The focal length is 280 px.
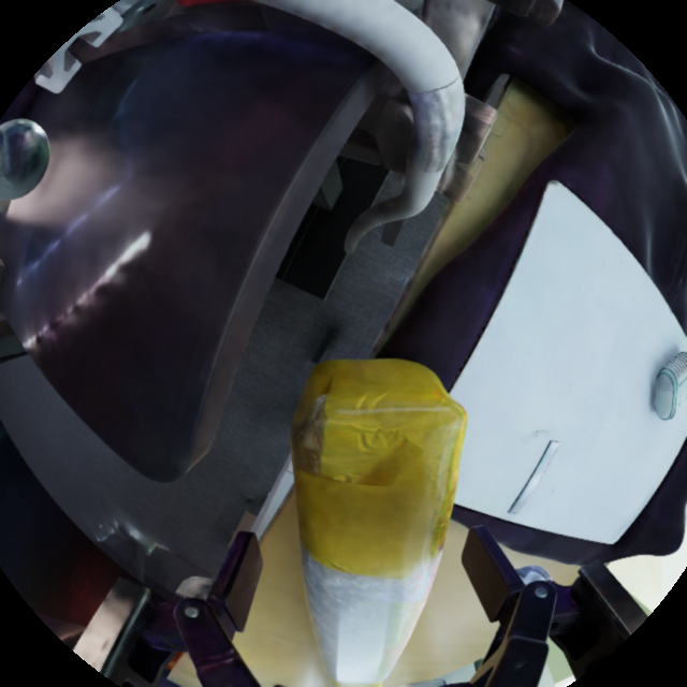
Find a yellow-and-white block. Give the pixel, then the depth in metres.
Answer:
[362, 456], 0.080 metres

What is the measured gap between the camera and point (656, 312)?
112 millimetres

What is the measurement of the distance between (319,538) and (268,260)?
0.325 ft

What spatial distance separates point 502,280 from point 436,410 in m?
0.087

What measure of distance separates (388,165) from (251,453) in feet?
3.416

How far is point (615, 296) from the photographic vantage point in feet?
0.380

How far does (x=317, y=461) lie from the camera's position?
8.2 centimetres

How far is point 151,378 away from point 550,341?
0.175 meters

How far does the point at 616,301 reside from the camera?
11.6 centimetres

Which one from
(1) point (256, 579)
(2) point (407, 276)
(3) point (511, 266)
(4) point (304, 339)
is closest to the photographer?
(1) point (256, 579)

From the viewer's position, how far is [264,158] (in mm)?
50

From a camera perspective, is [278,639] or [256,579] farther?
[278,639]

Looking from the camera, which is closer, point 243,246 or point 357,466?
point 243,246

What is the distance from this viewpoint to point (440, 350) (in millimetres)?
130

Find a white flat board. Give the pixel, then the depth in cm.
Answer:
[550,350], 12.6 cm

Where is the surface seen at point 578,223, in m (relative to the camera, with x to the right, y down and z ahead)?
(0.135, -0.069, 0.112)

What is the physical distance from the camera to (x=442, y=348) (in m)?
0.130

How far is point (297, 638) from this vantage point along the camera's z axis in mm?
226

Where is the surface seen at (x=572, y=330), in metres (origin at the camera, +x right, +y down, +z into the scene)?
(0.130, -0.008, 0.123)
